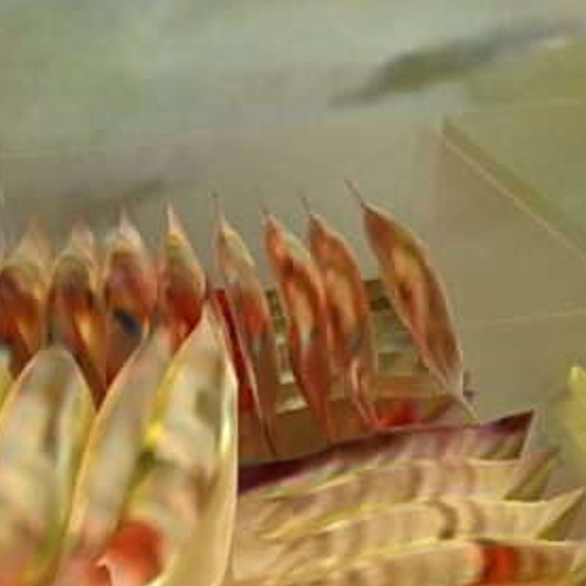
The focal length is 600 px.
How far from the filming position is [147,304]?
239 millimetres

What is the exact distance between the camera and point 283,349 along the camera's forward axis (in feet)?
0.977

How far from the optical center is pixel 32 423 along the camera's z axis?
0.438ft

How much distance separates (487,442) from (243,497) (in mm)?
98

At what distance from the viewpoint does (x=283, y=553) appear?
201mm

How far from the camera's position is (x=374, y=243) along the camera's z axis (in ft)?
0.862

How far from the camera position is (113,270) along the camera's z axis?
0.760ft

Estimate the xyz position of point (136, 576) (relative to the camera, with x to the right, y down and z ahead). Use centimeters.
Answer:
(-3.4, 6.1, 12.5)

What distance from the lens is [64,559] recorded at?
11.6 cm

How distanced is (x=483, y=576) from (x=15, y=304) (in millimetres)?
186

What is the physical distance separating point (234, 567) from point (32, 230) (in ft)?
0.592

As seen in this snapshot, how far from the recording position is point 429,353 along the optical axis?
233mm

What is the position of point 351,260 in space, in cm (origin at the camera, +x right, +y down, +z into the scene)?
(2.2, -1.3, 24.3)

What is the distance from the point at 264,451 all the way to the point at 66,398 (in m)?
0.141

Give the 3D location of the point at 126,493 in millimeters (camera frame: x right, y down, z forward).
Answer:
(-37, 44, 127)

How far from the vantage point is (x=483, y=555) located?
185 mm
